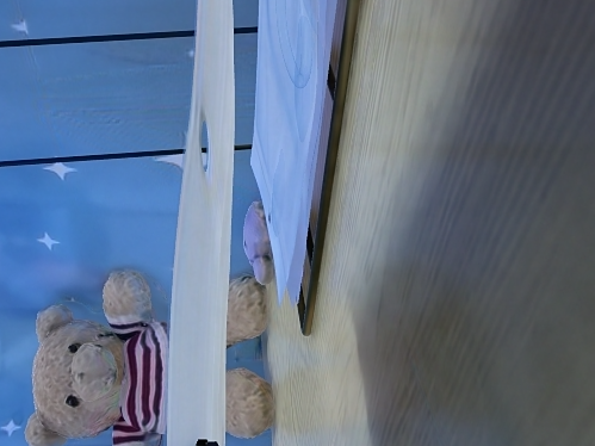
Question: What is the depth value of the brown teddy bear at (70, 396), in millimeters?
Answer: Its depth is about 709 millimeters.

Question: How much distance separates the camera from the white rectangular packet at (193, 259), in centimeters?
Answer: Around 7.2 centimeters.

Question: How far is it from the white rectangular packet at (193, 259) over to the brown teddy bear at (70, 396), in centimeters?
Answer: Around 70.5 centimeters, point to point.

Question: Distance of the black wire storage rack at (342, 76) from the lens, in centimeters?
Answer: 30.9 centimeters or so.

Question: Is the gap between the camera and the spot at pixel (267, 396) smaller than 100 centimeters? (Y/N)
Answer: Y.

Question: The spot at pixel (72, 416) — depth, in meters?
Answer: Maybe 0.713 meters.

